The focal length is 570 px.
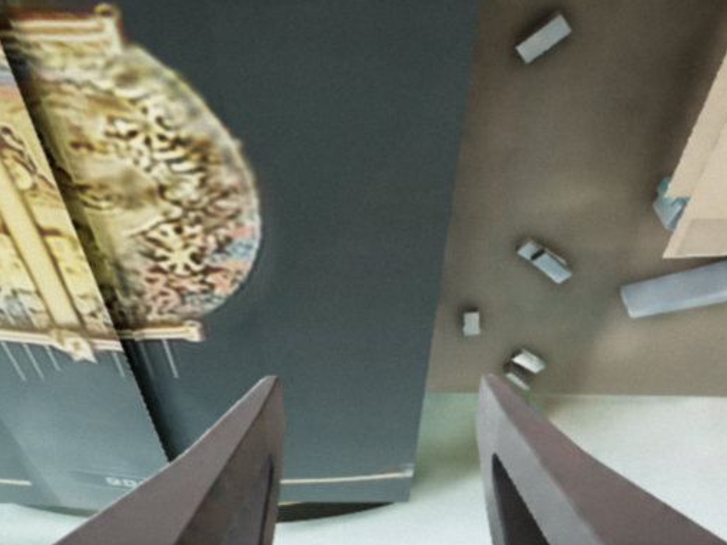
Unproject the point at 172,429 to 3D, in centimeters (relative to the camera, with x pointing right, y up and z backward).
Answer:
(-9.2, -7.6, -27.3)

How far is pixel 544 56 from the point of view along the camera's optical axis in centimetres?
24.5

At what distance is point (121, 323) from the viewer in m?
0.221

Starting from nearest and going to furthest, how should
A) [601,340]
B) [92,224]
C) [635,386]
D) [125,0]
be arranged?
[125,0]
[92,224]
[601,340]
[635,386]

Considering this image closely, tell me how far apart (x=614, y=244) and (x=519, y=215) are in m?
0.061

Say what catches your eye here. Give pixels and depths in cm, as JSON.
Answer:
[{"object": "small grey block", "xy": [545, 261], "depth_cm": 31.6}, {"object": "blue-grey tapered bar", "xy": [660, 300], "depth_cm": 32.5}]

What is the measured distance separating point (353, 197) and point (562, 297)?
21.2 centimetres

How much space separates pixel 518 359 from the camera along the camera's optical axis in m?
0.386

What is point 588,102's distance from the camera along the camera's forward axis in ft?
0.853

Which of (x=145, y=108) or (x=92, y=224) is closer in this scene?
(x=145, y=108)

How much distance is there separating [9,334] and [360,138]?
163mm

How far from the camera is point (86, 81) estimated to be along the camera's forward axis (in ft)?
0.514

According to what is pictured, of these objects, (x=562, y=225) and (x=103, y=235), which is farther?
(x=562, y=225)

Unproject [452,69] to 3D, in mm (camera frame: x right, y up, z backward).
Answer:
(25, 57, -158)

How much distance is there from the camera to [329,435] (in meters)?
0.282

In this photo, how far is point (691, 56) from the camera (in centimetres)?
24.4

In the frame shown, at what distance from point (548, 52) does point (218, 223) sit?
0.160m

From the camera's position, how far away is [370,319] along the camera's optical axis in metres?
0.225
